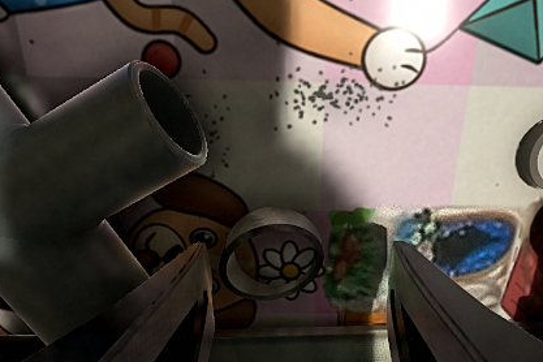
| the gray pipe ring seen at <245, 283> width (real) | 28 mm |
| further back: the gray pipe ring seen at <245, 283> or the long gray pipe seen at <30, 189> | the gray pipe ring |
